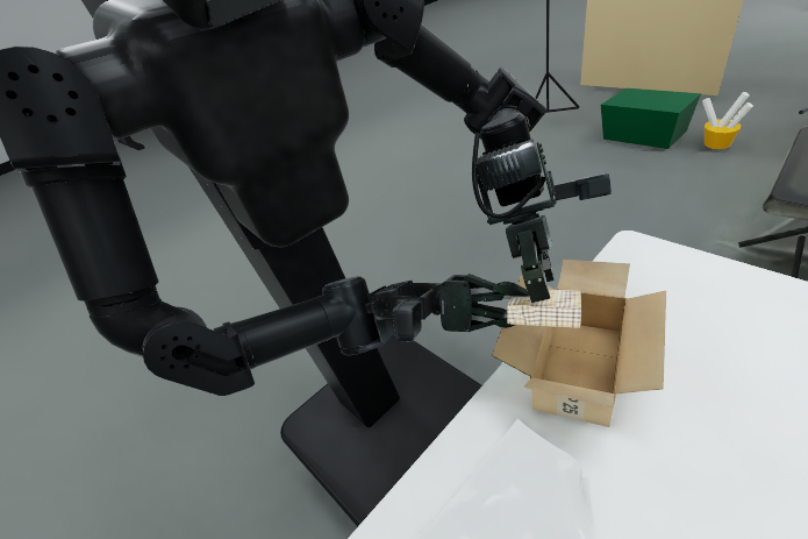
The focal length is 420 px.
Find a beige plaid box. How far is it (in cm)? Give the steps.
Location: (550, 314)
Edges: (508, 309), (581, 309)
Size in the image = 581 - 508 = 73 px
True size ≈ 10.0 cm
Distance from the camera = focal length × true size / size in the image = 420 × 10.0 / 73 = 57.5 cm
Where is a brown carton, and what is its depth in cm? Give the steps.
Location: (574, 368)
Edges: (535, 410), (638, 295)
Size in the image = √((638 - 535)² + (410 - 295)²) = 154 px
True size ≈ 28.4 cm
Distance from the camera = focal length × true size / size in the image = 420 × 28.4 / 154 = 77.5 cm
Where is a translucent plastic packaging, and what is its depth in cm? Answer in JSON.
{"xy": [540, 534], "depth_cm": 60.1}
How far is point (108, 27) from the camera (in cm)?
50.8
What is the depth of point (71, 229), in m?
0.476
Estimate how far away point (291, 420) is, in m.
1.467
